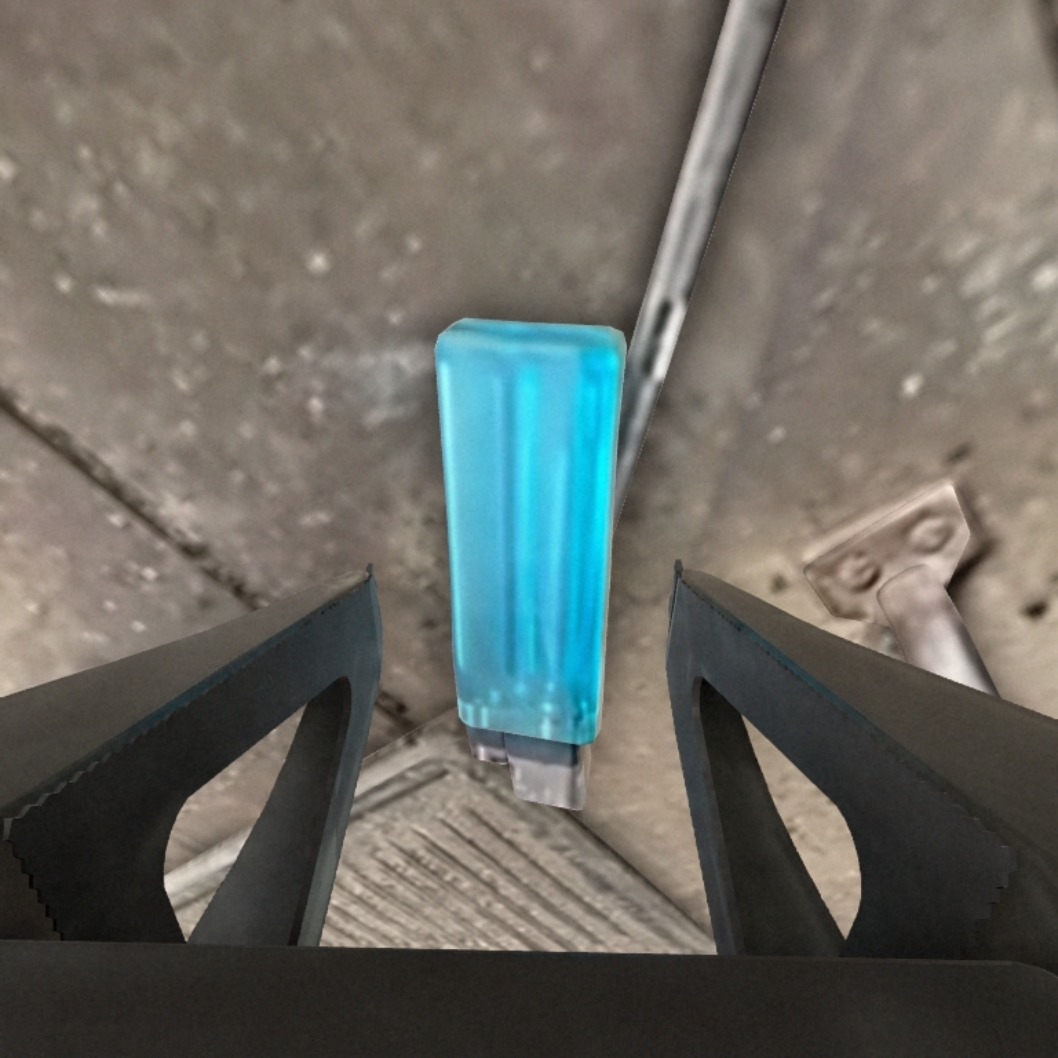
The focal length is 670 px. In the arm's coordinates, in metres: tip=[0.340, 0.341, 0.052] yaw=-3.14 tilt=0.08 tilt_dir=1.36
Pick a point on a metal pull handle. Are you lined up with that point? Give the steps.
Metal pull handle: at (905, 547)
Spot straight below the gripper: (523, 580)
Gap right in the picture ≈ 0.063 m
Gap up in the picture ≈ 0.006 m
Picture right, in the arm's axes = (cos(yaw), sin(yaw)) = (cos(-3.14), sin(-3.14)) = (-1.000, -0.002)
Picture up, in the arm's axes = (-sin(yaw), cos(yaw)) = (0.002, -1.000)
Move = gap right × picture right + gap up × picture up = 0.063 × (-1.000, -0.002) + 0.006 × (0.002, -1.000) = (-0.063, -0.006) m
New position = tip + move = (0.340, 0.341) + (-0.063, -0.006) = (0.277, 0.335) m
Length of the move = √((-0.063)² + (-0.006)²) = 0.063 m
Lined up (within 0.02 m)? 0.063 ≥ 0.02, so no
